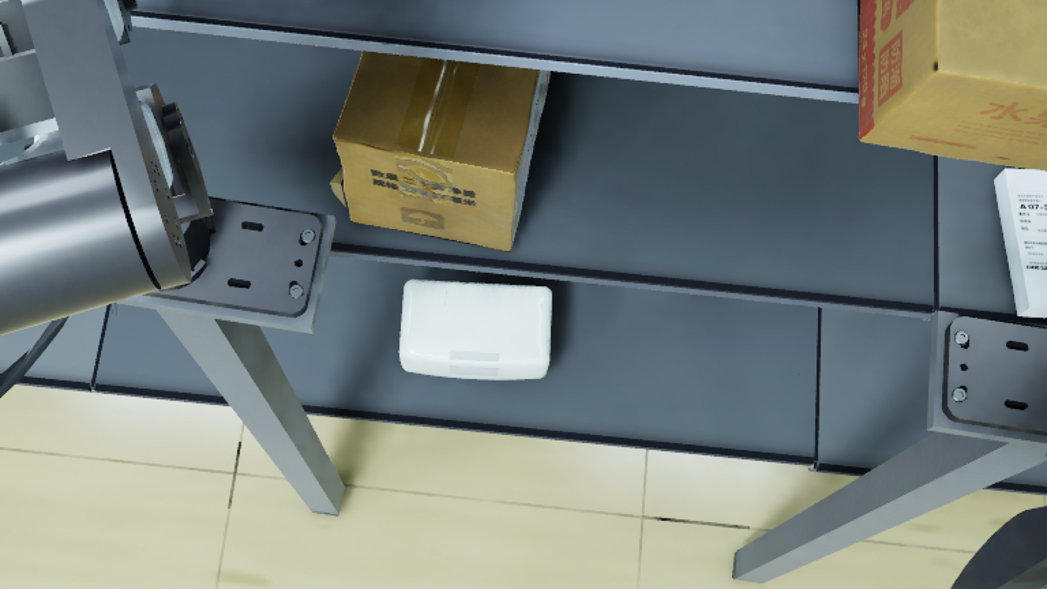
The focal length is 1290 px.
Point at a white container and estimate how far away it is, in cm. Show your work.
Location: (502, 340)
Edges: (401, 326), (550, 335)
Apparent size = sqrt((550 - 401)^2 + (335 - 326)^2) = 149 px
Real size: about 19.5 cm
Distance = focal length * real size / apparent size = 1290 * 19.5 / 149 = 168.8 cm
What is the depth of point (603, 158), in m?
1.387
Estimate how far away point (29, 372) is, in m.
1.768
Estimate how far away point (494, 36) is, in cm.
91.8
